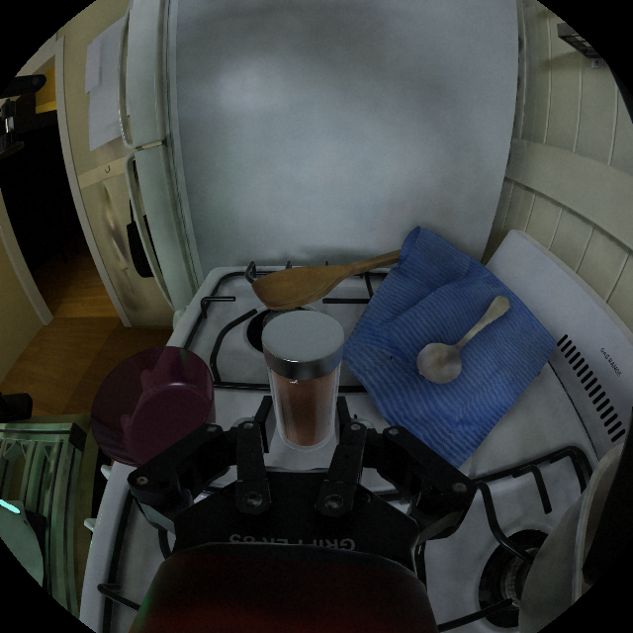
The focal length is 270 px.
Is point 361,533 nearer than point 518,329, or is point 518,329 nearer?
point 361,533

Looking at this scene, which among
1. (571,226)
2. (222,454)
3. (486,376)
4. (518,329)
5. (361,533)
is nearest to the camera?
(361,533)

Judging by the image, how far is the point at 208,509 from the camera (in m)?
0.070

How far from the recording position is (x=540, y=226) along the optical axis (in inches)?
14.76

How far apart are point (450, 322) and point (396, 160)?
308 millimetres

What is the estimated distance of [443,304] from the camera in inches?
10.90

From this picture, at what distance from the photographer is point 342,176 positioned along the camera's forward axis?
420 millimetres

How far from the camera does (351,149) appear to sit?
388 mm

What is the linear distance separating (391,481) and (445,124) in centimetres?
51.3

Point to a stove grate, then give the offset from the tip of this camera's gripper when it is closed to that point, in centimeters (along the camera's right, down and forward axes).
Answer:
[482,485], offset (13.2, 6.5, -2.8)

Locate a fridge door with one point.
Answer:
(180, 294)

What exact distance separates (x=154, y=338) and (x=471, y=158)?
6.392 ft

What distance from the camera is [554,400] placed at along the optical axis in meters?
0.218

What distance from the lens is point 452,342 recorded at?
25.2 centimetres

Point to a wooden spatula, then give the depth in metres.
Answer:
(289, 283), 0.329 metres

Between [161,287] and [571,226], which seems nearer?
[571,226]

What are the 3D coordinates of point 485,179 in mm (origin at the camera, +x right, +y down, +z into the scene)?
(327, -266, 395)

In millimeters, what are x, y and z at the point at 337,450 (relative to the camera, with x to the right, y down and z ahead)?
(9, 56, 101)

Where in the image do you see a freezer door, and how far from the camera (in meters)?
(152, 103), 0.304 meters

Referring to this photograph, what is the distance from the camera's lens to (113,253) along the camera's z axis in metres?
1.328

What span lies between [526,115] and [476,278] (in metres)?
0.436
